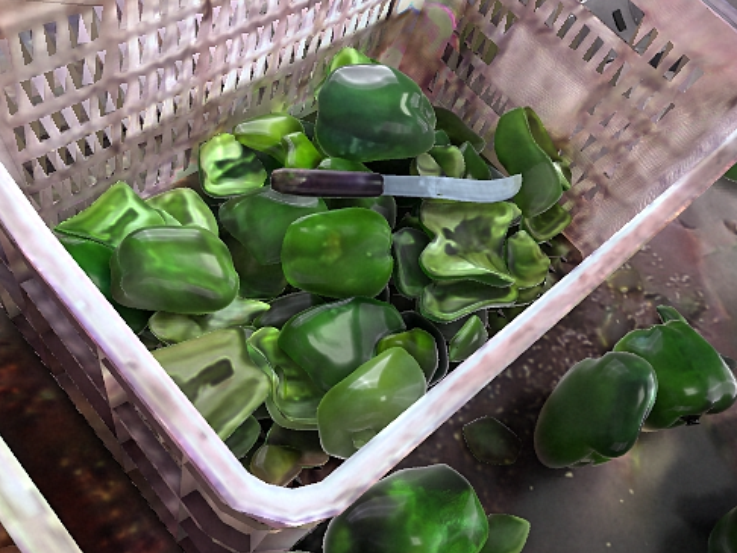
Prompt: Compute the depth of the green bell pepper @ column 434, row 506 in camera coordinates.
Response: 0.494 m

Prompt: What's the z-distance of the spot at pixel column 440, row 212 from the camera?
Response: 0.646 m

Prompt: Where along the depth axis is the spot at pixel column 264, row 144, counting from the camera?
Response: 0.655 m

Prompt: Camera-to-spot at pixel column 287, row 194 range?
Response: 0.597 m

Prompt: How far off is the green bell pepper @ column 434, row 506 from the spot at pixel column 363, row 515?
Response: 0.051 m

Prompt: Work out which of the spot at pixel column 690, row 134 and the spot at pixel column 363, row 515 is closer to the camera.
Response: the spot at pixel column 363, row 515

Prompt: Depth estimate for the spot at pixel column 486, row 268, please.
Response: 0.637 m

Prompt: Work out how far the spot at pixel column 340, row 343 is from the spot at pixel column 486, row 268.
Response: 0.151 m

